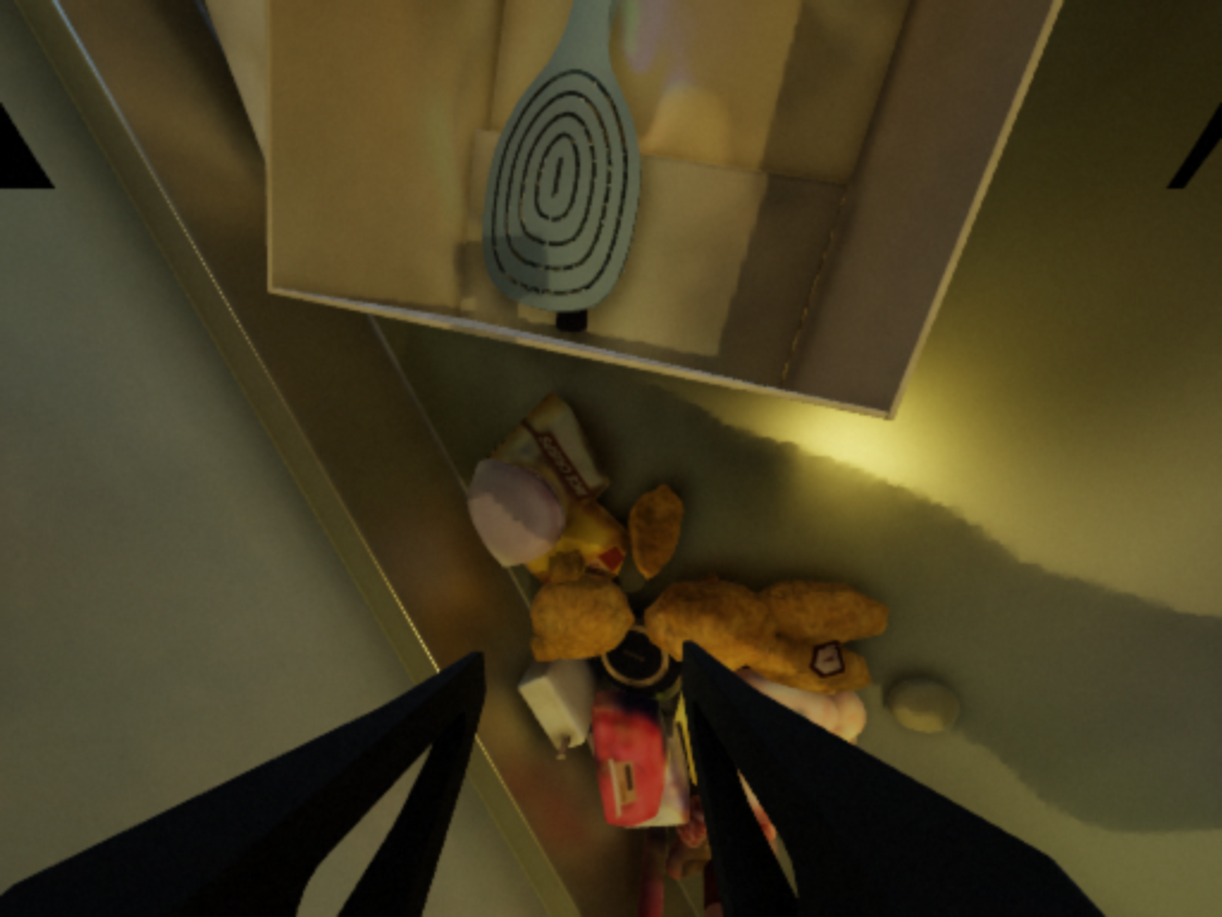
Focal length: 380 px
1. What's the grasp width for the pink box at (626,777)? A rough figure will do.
5 cm
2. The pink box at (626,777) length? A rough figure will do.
9 cm
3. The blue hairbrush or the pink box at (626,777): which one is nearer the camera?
the blue hairbrush
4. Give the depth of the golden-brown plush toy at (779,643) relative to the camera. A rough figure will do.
25 cm
